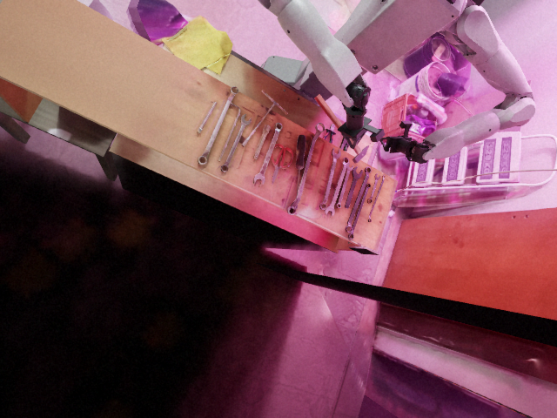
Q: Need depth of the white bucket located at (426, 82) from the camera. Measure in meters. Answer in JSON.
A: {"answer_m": 2.7}
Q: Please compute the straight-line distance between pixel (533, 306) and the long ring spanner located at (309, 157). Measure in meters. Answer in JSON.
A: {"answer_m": 1.5}
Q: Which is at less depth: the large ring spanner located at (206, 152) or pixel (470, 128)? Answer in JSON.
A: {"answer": "large ring spanner located at (206, 152)"}
